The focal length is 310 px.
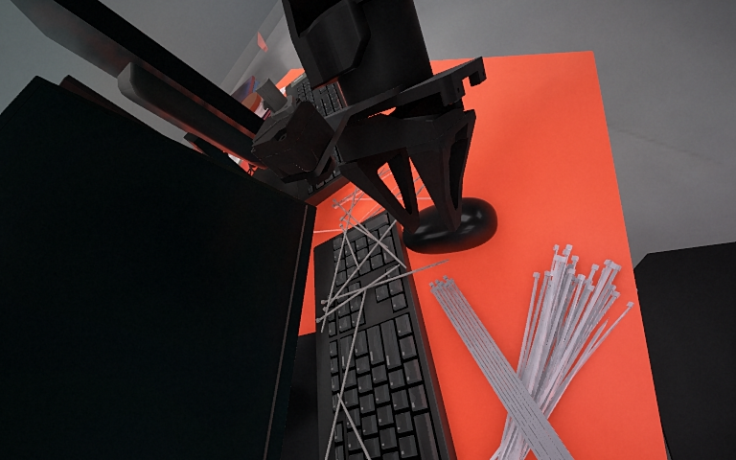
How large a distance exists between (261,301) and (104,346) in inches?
4.92

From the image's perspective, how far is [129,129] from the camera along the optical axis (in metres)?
0.296

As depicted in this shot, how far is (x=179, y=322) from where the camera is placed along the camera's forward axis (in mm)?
268

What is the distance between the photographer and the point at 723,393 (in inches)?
19.97

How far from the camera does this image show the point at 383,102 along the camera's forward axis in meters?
0.170

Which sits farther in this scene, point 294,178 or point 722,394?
point 722,394

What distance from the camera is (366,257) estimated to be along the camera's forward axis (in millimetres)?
393

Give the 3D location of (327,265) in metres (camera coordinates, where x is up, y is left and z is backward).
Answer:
(-0.050, 0.057, -0.434)

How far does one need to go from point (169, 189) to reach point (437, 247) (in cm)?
27.9

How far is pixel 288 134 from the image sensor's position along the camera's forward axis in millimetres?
122

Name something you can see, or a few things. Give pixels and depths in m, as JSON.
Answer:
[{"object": "black keyboard", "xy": [395, 399], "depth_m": 0.297}]

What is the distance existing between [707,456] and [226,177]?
2.678ft

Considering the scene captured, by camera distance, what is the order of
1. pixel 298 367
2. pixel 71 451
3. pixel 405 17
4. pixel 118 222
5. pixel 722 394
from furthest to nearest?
pixel 722 394 > pixel 298 367 > pixel 118 222 > pixel 71 451 > pixel 405 17

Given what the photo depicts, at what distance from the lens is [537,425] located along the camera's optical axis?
0.219m

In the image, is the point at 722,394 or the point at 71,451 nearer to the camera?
the point at 71,451

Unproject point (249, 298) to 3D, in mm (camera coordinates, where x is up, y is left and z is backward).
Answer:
(-69, 120, -316)

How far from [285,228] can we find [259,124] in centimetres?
12.0

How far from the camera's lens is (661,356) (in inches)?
22.29
